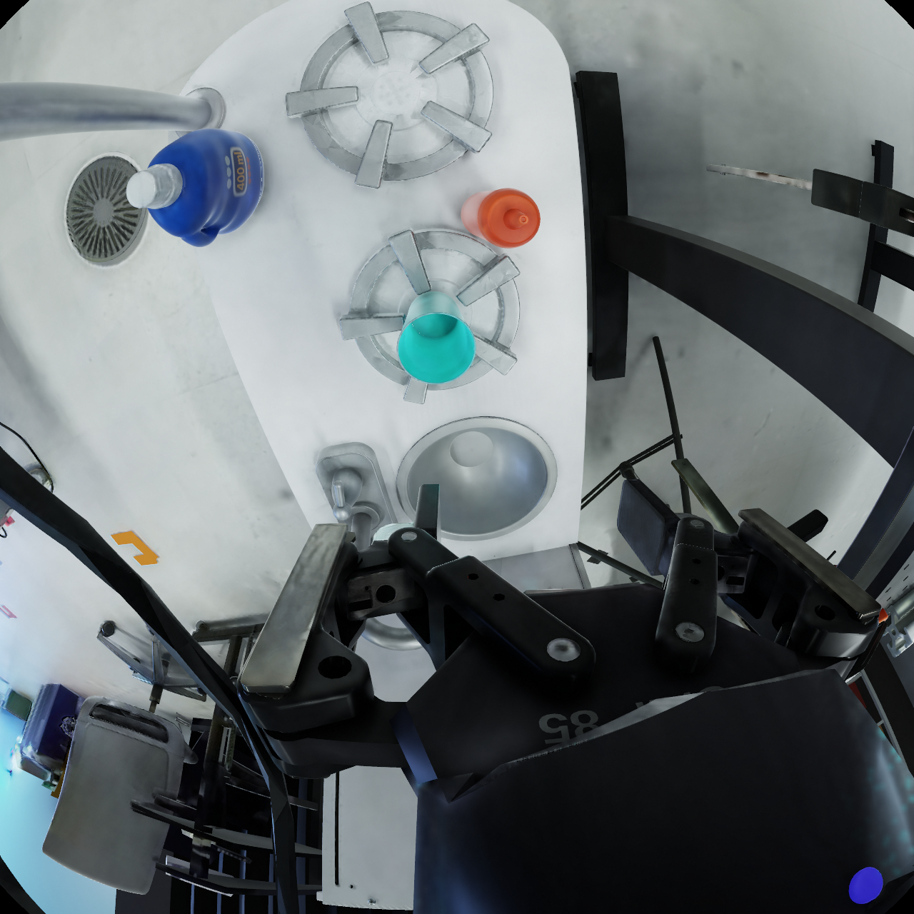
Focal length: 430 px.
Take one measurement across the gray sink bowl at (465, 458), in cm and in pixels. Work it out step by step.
Physical size ≈ 16.3 cm
Edge pixels: (397, 498), (555, 459)
Size in pixels = √((555 − 397)² + (498 − 459)²) = 163 px
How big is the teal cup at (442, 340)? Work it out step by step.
Physical size ≈ 4.8 cm
Edge pixels: (402, 326), (475, 353)
Size in pixels = √((475 − 402)² + (353 − 326)²) = 78 px
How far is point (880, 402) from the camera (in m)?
0.20
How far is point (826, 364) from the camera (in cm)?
25.6
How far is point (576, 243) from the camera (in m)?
0.30
